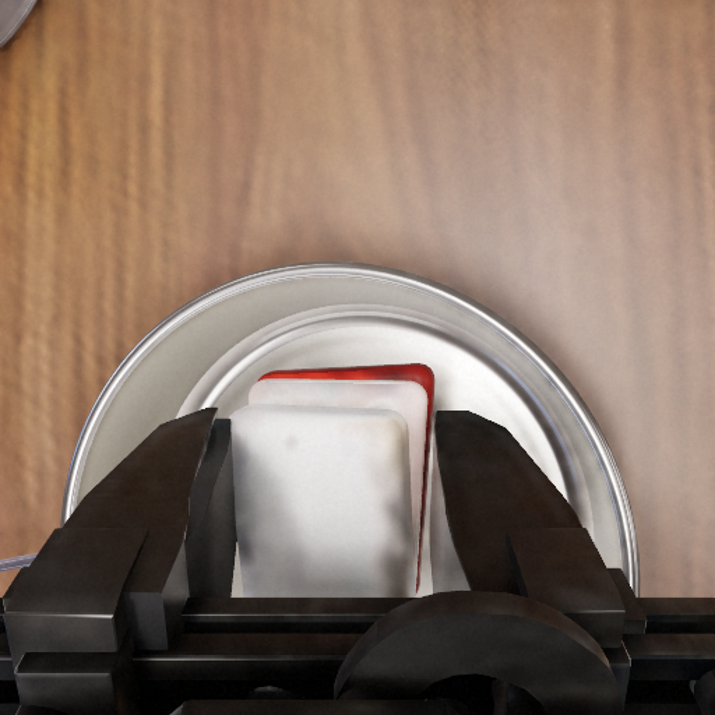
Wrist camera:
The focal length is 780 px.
Comparing how far pixel <4, 550> and pixel <468, 465> are from the camera, the farther is pixel <4, 550>.
Of pixel <333, 509> and pixel <472, 679>, the lower depth value goes to pixel <472, 679>.
The distance from the camera to pixel <395, 578> is 4.8 in.
By my estimate, pixel <707, 45> is 5.7 in from the camera.
Looking through the camera, pixel <236, 623> is about 3.7 in away.
